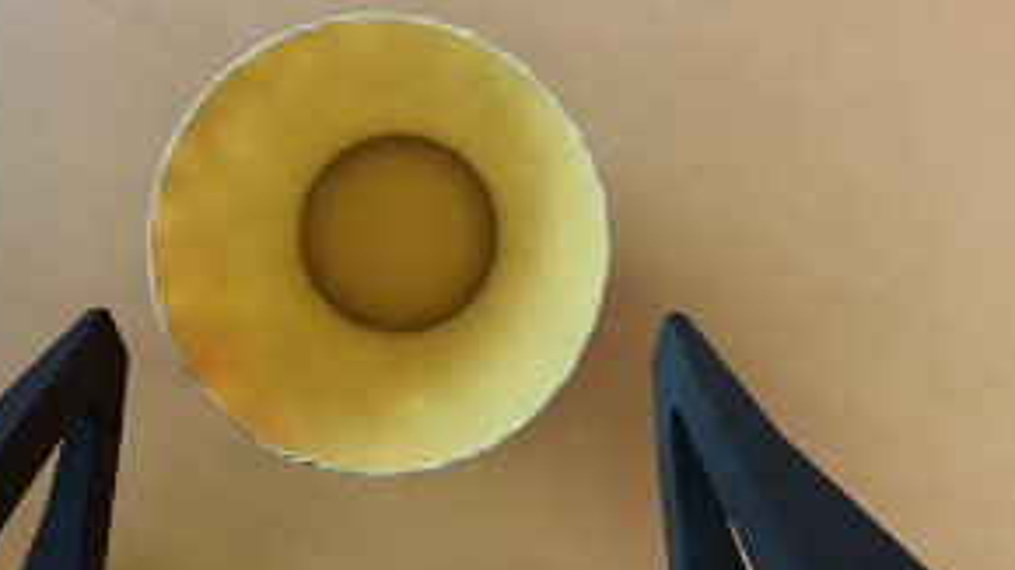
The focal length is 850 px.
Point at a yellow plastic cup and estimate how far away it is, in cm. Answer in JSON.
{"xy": [369, 305], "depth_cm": 21.5}
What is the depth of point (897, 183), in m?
0.220
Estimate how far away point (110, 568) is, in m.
0.218
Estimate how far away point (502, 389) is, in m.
0.151
